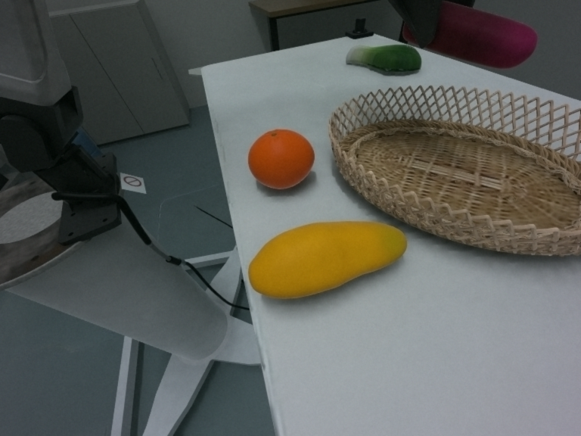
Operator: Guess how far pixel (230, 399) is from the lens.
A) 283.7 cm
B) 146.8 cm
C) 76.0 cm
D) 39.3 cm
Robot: C
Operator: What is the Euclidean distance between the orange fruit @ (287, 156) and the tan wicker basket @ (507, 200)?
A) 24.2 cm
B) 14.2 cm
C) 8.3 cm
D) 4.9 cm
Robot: A
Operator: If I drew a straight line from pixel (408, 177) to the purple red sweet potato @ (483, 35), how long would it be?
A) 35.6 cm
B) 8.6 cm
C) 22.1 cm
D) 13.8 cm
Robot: D
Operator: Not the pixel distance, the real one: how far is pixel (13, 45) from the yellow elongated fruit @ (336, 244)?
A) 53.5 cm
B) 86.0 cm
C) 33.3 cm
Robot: C
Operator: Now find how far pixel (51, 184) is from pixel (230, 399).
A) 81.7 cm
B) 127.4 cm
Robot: A
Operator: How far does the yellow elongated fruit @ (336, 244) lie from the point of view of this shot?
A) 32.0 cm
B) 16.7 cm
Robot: B
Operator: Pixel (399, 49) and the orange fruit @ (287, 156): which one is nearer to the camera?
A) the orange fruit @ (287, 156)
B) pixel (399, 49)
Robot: A
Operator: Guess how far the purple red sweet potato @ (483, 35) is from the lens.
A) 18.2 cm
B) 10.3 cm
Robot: A
